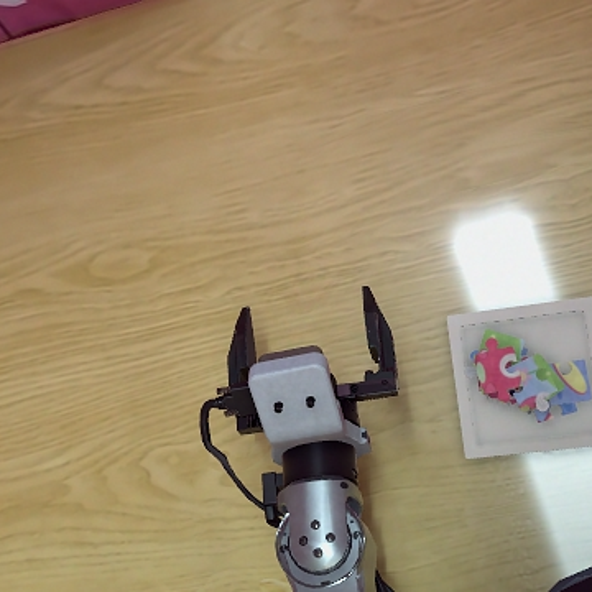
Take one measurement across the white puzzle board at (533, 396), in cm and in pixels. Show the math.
Actual size ≈ 11.0 cm
Opposite edges: (521, 306), (541, 452)
Apparent size = √((541 - 521)² + (452 - 306)²) = 147 px
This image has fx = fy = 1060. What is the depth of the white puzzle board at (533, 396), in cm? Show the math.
Depth = focal length × actual size / apparent size = 1060 × 11.0 / 147 = 79.3 cm
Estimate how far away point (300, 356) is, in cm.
64.0
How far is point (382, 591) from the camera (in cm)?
68.4
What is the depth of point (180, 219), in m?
0.890
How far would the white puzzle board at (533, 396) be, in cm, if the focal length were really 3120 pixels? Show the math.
Depth = focal length × actual size / apparent size = 3120 × 11.0 / 147 = 233.5 cm
